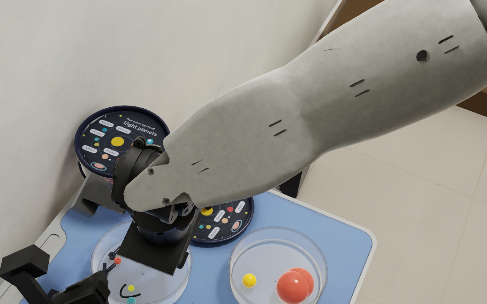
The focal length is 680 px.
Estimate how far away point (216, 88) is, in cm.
141.7
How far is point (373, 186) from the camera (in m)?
1.956
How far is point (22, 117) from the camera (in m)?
0.779
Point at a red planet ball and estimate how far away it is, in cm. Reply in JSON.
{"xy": [296, 286], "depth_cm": 82.2}
